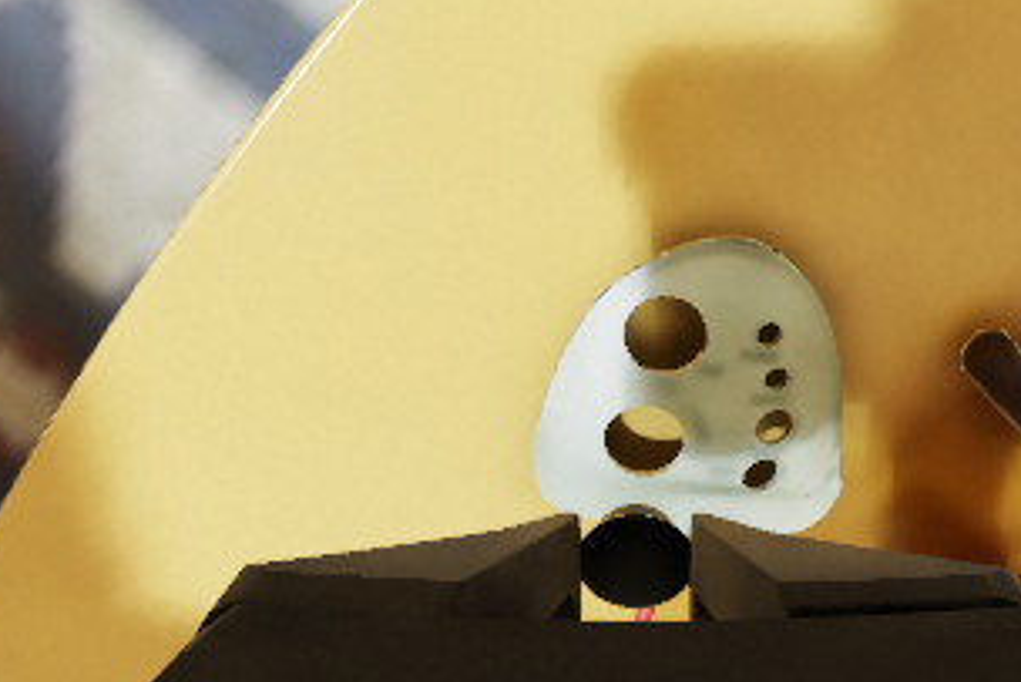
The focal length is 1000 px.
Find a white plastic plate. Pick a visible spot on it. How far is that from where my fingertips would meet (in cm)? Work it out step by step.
Where the fingertips would meet: pixel (635, 555), depth ≈ 14.4 cm
White plastic plate: pixel (706, 482), depth ≈ 18.6 cm
Forward = object depth - fingertip depth = 18.6 - 14.4 = 4.2 cm
Right of the fingertips ≈ 1.3 cm
Down from the fingertips ≈ -0.4 cm
Straight-line distance = √(forward² + right² + down²) = √(4.2² + 1.3² + (-0.4)²) = 4.4 cm
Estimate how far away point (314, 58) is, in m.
0.148
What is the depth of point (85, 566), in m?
0.196
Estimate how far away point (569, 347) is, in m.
0.178
